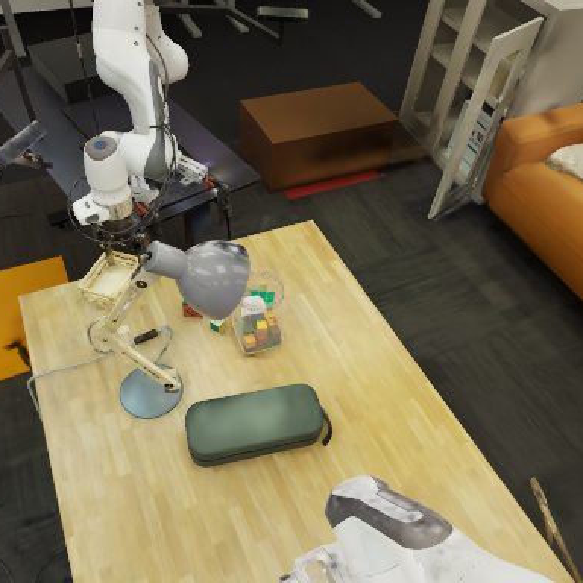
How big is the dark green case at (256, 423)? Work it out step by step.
True size: about 31.4 cm
Endpoints: (186, 437), (326, 411)
Size in the image = sqrt((326 - 186)^2 + (437 - 411)^2) = 142 px
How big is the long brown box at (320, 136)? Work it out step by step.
True size: about 92.7 cm
Endpoints: (240, 149), (397, 124)
Size in the image = sqrt((397 - 240)^2 + (149 - 124)^2) = 159 px
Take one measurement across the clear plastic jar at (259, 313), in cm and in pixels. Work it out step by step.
True size: about 20.5 cm
Endpoints: (259, 272), (259, 350)
Size in the image = 350 - 272 = 78 px
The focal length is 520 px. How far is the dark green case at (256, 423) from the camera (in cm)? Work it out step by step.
Distance = focal length * true size / size in the image = 520 * 31.4 / 142 = 115.0 cm
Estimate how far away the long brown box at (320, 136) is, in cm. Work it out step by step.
Distance = focal length * true size / size in the image = 520 * 92.7 / 159 = 303.2 cm
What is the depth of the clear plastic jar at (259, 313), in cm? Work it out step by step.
Distance = focal length * true size / size in the image = 520 * 20.5 / 78 = 136.7 cm
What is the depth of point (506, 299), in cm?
256.6
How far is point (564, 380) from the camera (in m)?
2.279
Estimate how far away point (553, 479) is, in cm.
197.5
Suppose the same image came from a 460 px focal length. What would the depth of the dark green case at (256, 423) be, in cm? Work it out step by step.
Distance = focal length * true size / size in the image = 460 * 31.4 / 142 = 101.7 cm
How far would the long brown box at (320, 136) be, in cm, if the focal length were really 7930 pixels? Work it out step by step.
Distance = focal length * true size / size in the image = 7930 * 92.7 / 159 = 4623.3 cm
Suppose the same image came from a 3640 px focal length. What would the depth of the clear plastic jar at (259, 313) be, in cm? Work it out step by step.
Distance = focal length * true size / size in the image = 3640 * 20.5 / 78 = 956.7 cm
